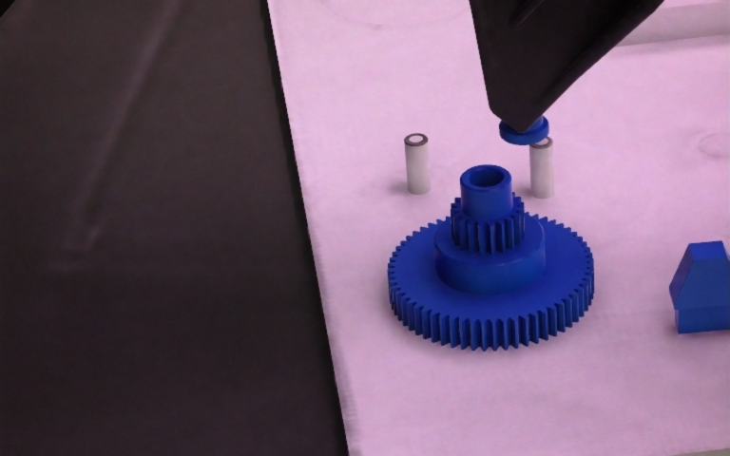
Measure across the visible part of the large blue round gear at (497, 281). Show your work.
True size ≈ 6.1 cm
Endpoints: (388, 287), (593, 277)
Size in pixels = √((593 - 388)² + (287 - 277)²) = 205 px
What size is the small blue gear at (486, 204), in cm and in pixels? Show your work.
True size ≈ 2.6 cm
Endpoints: (485, 164), (489, 252)
Size in pixels = √((489 - 485)² + (252 - 164)²) = 88 px
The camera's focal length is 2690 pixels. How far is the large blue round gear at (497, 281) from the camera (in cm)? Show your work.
Distance from the camera = focal length · true size / size in pixels = 2690 · 6.1 / 205 = 80.0 cm
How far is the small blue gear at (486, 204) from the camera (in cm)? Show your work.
Distance from the camera = focal length · true size / size in pixels = 2690 · 2.6 / 88 = 79.5 cm
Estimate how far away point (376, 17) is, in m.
0.970
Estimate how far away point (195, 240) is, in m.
0.866
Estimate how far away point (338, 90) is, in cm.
92.7
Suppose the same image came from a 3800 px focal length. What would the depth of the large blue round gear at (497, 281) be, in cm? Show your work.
Distance from the camera = focal length · true size / size in pixels = 3800 · 6.1 / 205 = 113.1 cm
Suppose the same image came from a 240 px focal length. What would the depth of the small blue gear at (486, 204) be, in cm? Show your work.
Distance from the camera = focal length · true size / size in pixels = 240 · 2.6 / 88 = 7.1 cm
